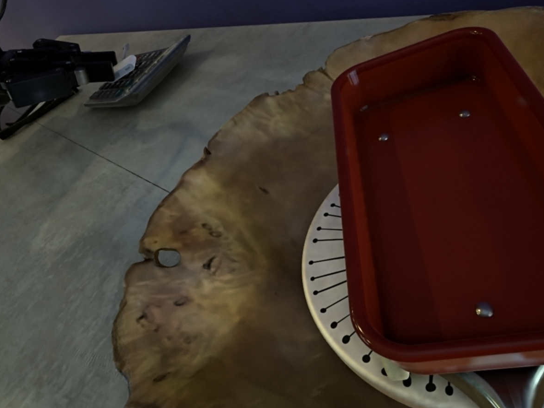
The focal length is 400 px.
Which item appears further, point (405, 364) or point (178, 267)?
point (178, 267)

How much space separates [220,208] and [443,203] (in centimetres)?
11.5

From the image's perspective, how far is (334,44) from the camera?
339 millimetres

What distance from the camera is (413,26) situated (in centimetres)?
20.9

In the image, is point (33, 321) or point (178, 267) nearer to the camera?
point (178, 267)

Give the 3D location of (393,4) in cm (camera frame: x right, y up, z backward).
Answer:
(10.8, 17.8, -35.3)

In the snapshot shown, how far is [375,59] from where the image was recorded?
0.132 meters

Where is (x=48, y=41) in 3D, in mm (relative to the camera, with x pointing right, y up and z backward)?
(-273, 199, -483)

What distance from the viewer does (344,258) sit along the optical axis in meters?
0.138

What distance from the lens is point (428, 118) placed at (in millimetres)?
127

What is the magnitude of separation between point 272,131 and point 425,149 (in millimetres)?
110

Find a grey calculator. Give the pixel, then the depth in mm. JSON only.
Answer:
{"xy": [106, 96], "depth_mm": 468}

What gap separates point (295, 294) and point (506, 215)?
9.5 centimetres

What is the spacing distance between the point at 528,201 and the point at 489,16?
139mm

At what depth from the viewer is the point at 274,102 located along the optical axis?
0.713ft

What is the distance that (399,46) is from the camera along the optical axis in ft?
0.691

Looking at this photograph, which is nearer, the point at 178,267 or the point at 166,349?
the point at 166,349

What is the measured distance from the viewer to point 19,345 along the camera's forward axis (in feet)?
0.861

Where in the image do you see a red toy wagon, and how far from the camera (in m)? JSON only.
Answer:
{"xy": [495, 210], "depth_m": 0.097}
